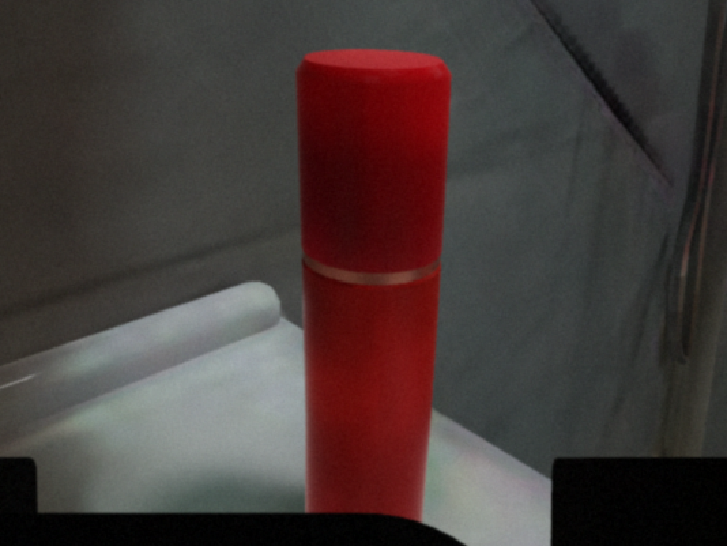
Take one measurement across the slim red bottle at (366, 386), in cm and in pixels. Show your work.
Real size ≈ 3.3 cm
Edges: (305, 384), (432, 389)
Size in pixels = √((432 − 305)² + (389 − 384)²) = 127 px
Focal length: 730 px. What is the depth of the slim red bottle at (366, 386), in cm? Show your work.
Depth = focal length × real size ÷ size in pixels = 730 × 3.3 ÷ 127 = 19.0 cm
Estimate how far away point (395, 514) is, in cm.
19.4
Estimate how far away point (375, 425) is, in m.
0.181
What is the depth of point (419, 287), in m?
0.171
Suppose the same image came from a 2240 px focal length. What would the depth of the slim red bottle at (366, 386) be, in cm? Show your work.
Depth = focal length × real size ÷ size in pixels = 2240 × 3.3 ÷ 127 = 58.2 cm
